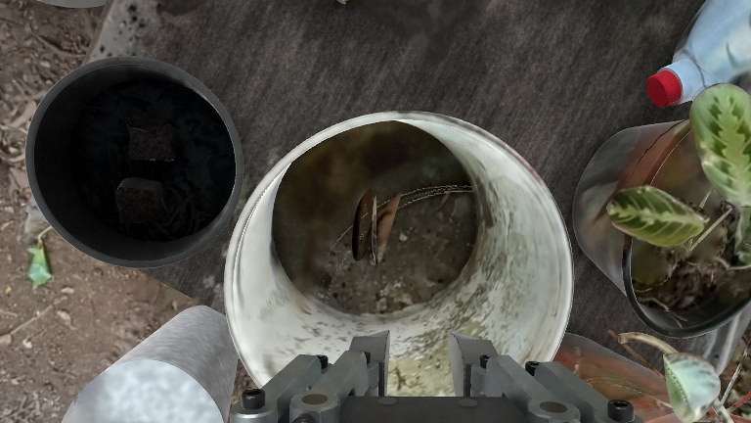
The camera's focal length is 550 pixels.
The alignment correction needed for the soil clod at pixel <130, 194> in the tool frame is 206 millimeters to the left and 55 millimeters up.
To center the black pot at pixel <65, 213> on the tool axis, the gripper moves 245 millimeters to the left and 42 millimeters up.
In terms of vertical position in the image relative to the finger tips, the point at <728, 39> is further up.
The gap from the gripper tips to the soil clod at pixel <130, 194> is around 267 millimeters.
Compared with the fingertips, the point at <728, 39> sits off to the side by 241 millimeters to the right.
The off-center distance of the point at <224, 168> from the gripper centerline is 142 millimeters to the left.
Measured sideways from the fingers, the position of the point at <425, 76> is 11 millimeters to the right.
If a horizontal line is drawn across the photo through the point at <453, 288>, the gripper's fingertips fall below it.
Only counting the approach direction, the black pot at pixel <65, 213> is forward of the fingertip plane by 143 millimeters.
